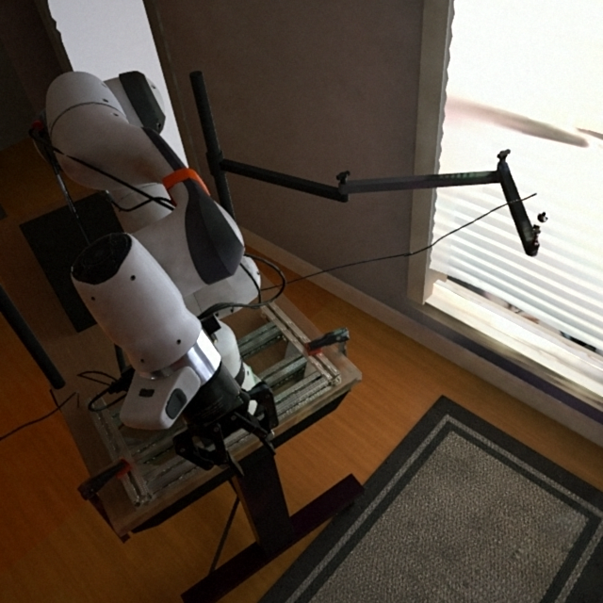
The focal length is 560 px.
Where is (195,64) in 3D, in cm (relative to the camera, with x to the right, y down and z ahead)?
(-42.3, -94.6, 224.9)

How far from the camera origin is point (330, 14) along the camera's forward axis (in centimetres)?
165.3

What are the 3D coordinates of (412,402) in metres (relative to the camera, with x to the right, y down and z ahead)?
(0.414, 0.379, 2.107)

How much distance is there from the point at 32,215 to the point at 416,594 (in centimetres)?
170.2

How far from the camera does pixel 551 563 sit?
1.668 metres

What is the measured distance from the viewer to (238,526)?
6.048ft

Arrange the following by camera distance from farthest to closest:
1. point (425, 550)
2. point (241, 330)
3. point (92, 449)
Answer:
point (425, 550)
point (241, 330)
point (92, 449)

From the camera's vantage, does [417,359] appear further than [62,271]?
Yes

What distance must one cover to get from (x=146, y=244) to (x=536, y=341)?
5.307 ft

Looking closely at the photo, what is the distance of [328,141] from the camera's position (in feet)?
6.503

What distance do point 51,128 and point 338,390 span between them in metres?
0.801

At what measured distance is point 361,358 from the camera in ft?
7.459

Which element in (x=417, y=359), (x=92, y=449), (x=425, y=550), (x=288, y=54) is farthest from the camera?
(x=417, y=359)

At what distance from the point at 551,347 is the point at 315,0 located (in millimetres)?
1327

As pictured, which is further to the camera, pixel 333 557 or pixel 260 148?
pixel 260 148

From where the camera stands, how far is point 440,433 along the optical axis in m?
2.000

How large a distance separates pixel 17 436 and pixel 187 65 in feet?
5.290

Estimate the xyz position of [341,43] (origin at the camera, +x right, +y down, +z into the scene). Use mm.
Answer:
(120, -772, 1688)

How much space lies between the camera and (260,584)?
171.2 centimetres

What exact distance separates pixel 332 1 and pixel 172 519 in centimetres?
169.3

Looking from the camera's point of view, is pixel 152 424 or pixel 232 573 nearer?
pixel 152 424

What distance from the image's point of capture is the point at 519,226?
1.025 m

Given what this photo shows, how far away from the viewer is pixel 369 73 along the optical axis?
168.0 cm
